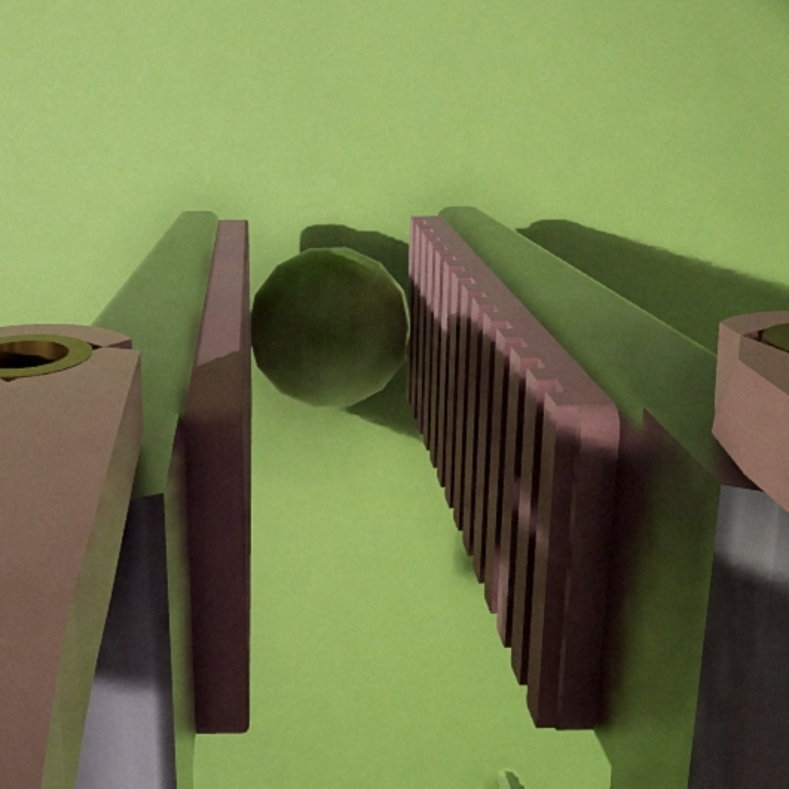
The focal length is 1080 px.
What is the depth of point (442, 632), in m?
0.14
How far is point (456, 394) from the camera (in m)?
0.09
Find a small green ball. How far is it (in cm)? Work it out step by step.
Location: (351, 302)
Edges: (330, 248), (330, 406)
Size in pixels = 406 - 248 = 158 px
Actual size: about 1.6 cm
Distance = focal length * actual size / size in pixels = 1080 * 1.6 / 158 = 10.9 cm
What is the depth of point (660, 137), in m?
0.13
